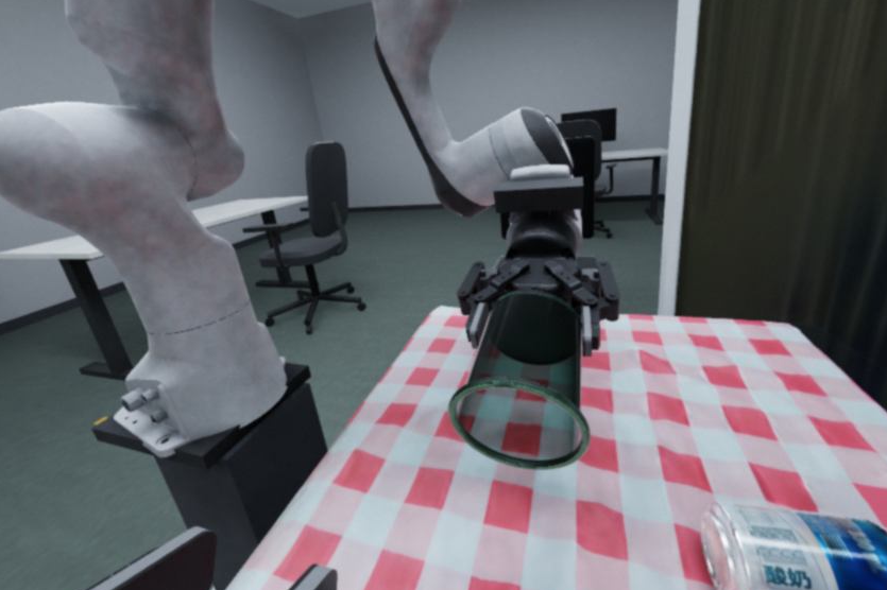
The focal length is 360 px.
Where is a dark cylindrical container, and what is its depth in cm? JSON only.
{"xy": [535, 430], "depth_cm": 26.7}
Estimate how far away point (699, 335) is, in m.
0.564
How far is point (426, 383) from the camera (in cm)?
51.1
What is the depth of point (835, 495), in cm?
31.9
